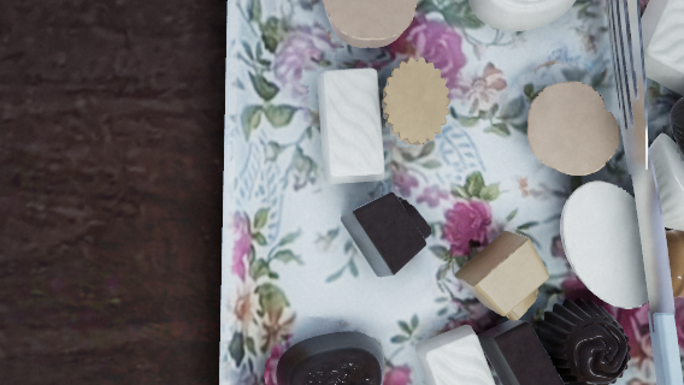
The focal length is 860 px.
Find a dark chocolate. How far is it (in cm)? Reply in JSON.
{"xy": [346, 362], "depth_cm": 24.4}
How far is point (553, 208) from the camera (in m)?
0.275
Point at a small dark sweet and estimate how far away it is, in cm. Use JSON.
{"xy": [531, 360], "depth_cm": 25.0}
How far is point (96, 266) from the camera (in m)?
0.261
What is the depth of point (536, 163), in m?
0.276
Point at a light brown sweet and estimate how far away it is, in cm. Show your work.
Location: (587, 132)
Edge pixels: (544, 89), (597, 170)
Size in the image = √((597 − 544)² + (170 − 89)²) = 97 px
True size ≈ 3.0 cm
Depth = focal length × true size ÷ size in the image = 860 × 3.0 ÷ 97 = 26.6 cm
